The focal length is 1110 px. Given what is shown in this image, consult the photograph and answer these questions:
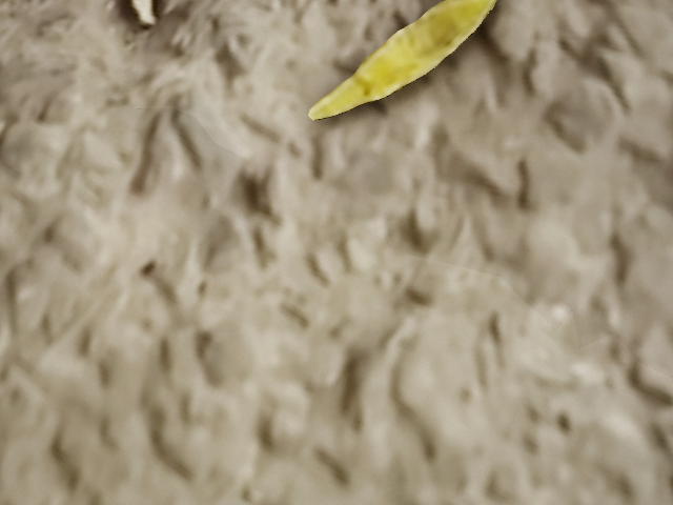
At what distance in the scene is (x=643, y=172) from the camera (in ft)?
1.308

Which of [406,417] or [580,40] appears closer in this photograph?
[406,417]

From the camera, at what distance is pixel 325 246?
16.24 inches

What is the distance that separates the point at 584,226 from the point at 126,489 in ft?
0.605

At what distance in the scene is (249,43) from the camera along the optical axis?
1.509 ft

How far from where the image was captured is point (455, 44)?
43.6cm

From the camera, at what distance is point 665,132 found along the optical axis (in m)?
0.401

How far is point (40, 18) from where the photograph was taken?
49.4 cm

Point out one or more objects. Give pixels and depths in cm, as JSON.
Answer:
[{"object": "yellow leaf", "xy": [444, 23], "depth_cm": 44.3}]

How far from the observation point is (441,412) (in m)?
0.368

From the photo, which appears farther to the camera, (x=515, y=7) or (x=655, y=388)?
(x=515, y=7)

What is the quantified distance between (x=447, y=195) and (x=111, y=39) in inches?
6.84

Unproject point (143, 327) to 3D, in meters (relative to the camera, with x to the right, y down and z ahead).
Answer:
(-0.071, 0.028, 0.409)

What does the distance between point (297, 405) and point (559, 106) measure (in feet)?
0.487

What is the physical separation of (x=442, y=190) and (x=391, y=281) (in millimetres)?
41

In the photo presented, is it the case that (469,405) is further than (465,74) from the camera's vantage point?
No

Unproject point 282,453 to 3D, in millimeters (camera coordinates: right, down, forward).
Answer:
(-18, 69, 376)

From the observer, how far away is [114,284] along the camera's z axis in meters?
0.420
